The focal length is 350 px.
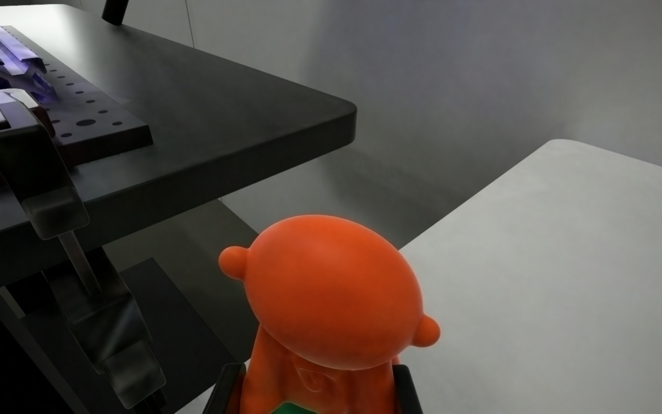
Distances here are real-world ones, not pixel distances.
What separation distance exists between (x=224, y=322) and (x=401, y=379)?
108.4cm

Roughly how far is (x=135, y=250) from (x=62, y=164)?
4.596 feet

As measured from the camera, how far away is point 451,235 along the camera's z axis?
0.311m

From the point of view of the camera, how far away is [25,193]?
12.0 centimetres

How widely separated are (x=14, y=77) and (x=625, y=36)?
1.932ft

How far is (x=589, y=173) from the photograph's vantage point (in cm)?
41.3

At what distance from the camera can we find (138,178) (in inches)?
7.02

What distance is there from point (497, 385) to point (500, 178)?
10.05 inches

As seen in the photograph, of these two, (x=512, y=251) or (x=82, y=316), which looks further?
(x=512, y=251)

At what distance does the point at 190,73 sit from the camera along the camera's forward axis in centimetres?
34.2

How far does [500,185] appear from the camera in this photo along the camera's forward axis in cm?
38.5

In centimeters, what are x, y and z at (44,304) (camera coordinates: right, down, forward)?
(-72.7, 24.7, 89.3)

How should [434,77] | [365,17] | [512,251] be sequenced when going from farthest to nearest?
1. [365,17]
2. [434,77]
3. [512,251]

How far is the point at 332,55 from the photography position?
0.773 metres

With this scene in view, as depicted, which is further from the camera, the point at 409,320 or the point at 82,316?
the point at 82,316

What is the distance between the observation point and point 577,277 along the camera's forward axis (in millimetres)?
274

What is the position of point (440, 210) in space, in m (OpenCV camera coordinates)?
(0.223, 0.008, 0.714)
